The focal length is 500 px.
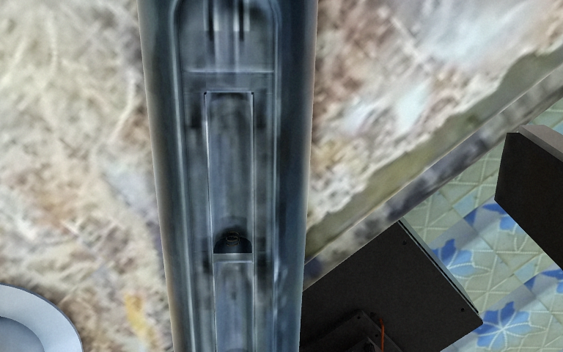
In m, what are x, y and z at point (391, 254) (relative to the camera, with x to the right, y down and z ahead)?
(0.206, 0.148, 0.943)

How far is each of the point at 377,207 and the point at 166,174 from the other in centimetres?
6.5

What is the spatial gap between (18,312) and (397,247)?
837mm

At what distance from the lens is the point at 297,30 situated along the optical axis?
0.393ft

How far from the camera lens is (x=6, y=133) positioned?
141 mm

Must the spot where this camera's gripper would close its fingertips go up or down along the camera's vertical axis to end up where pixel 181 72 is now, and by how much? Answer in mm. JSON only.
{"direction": "up", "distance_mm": 25}

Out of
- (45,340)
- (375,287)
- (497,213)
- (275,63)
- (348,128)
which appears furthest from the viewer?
(497,213)

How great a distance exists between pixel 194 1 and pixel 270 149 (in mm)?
42

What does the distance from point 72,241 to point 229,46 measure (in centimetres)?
8.1

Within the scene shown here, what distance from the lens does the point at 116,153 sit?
145 mm

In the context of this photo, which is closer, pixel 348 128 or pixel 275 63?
pixel 275 63

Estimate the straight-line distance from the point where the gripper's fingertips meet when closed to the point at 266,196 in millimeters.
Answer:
59

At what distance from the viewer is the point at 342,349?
1009mm

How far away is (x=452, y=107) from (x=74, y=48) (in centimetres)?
10.5

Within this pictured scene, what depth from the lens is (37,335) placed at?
16.5cm

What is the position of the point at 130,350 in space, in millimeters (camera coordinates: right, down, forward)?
(-52, 60, 173)

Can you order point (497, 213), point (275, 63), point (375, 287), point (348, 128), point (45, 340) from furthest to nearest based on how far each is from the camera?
point (497, 213) > point (375, 287) > point (45, 340) > point (348, 128) > point (275, 63)

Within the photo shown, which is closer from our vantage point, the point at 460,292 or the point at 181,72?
the point at 181,72

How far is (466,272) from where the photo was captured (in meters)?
1.42

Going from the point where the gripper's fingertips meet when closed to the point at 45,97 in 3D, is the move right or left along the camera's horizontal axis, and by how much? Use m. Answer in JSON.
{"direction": "left", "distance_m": 0.060}

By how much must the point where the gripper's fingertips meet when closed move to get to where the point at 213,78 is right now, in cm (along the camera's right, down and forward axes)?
(-1.2, -2.4, 4.5)

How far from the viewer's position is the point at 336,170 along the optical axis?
15.0 cm

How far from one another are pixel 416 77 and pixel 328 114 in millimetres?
26

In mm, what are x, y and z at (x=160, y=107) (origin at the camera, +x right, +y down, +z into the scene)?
(-30, -17, 126)

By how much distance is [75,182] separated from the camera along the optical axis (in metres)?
0.15

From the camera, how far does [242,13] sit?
0.12 meters

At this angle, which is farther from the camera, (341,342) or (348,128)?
(341,342)
